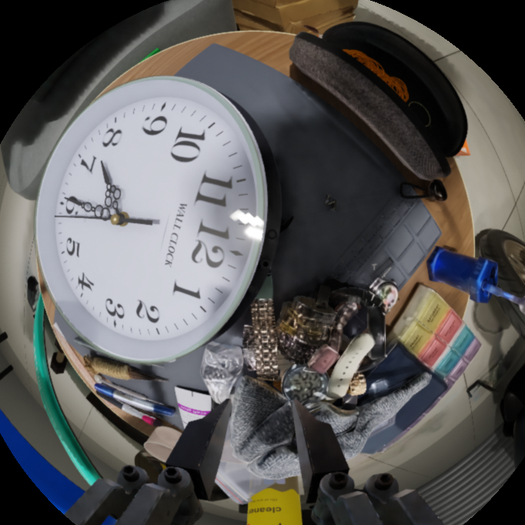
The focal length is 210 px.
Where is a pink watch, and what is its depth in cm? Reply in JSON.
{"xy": [335, 343], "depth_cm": 15.4}
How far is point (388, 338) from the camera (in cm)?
17.6
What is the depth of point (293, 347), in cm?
15.6
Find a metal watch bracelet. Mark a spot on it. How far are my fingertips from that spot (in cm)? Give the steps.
Where the fingertips would meet: pixel (261, 403), depth ≈ 10.5 cm
Metal watch bracelet: pixel (263, 326), depth ≈ 16.2 cm
Ahead = object depth - fingertip depth = 16.2 - 10.5 = 5.7 cm
Right of the fingertips ≈ 0.0 cm
Down from the fingertips ≈ -3.4 cm
Straight-line distance = sqrt(ahead^2 + right^2 + down^2) = sqrt(5.7^2 + 0.0^2 + (-3.4)^2) = 6.6 cm
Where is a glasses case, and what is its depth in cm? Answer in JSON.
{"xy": [444, 138], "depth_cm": 12.0}
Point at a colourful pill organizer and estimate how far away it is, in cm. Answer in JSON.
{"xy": [433, 329], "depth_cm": 15.4}
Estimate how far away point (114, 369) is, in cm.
18.6
